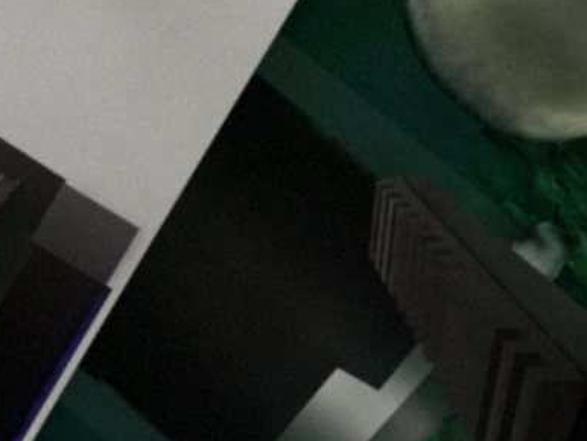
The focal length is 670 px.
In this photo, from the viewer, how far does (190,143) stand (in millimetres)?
187

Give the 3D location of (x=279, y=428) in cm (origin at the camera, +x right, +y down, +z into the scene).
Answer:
(-0.4, 5.9, 18.9)

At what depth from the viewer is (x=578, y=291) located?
196 millimetres

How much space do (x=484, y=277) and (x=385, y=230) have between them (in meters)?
0.028

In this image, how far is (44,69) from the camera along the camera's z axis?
0.184 meters

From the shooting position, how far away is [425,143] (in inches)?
7.60

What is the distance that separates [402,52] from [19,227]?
0.131 m

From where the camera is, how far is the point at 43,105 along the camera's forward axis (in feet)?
0.603

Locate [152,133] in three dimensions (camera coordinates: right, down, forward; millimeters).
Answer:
(-40, -24, 186)

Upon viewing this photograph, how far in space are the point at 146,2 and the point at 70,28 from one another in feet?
0.073

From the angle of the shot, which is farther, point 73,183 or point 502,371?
point 73,183

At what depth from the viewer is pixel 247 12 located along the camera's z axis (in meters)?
0.188

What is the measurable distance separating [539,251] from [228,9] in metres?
0.108

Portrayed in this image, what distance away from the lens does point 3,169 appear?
0.183m

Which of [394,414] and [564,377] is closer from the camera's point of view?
[564,377]

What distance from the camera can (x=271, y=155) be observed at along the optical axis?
188mm
